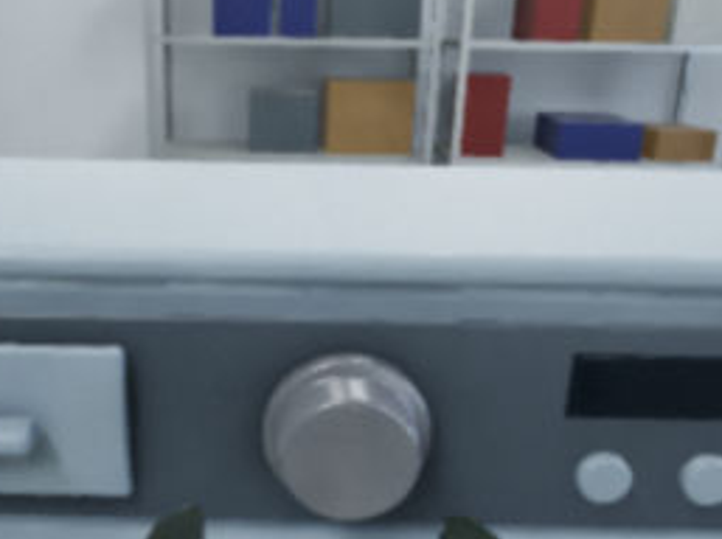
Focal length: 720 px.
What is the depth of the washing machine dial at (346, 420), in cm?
20.4
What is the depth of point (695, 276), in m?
0.201
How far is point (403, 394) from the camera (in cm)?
20.5
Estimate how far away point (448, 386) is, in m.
0.212
